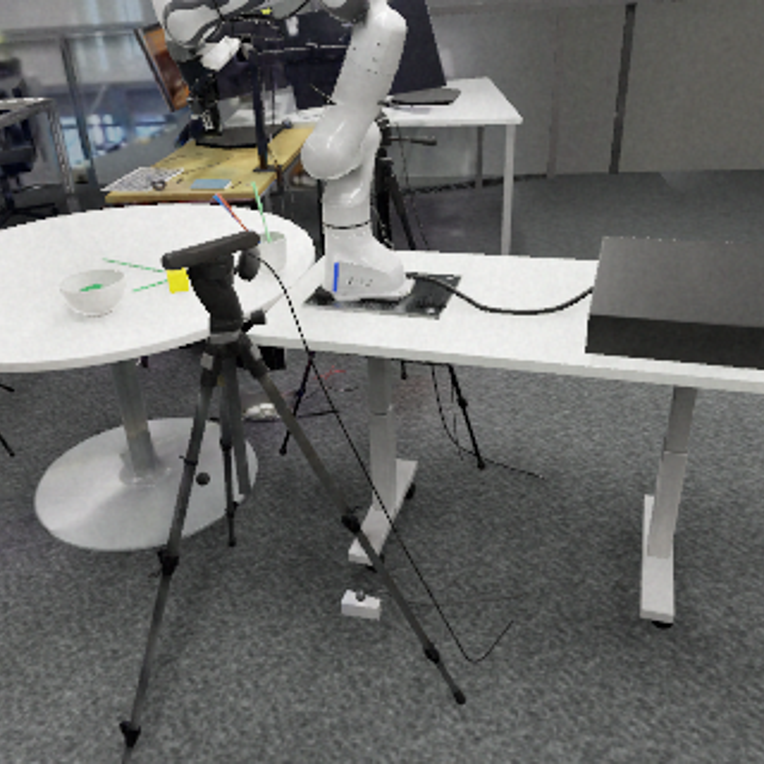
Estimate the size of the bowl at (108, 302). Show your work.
Physical span ~ 13.8 cm
Edges: (62, 293), (124, 293)
Span in the image = 124 - 62 = 62 px
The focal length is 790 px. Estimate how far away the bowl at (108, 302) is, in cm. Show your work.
Depth = focal length * physical span / span in the image = 790 * 13.8 / 62 = 175.8 cm
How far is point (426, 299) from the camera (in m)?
1.834
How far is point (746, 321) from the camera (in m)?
1.449
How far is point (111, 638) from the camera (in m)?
1.970
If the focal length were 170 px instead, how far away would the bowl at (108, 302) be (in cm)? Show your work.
Depth = focal length * physical span / span in the image = 170 * 13.8 / 62 = 37.8 cm
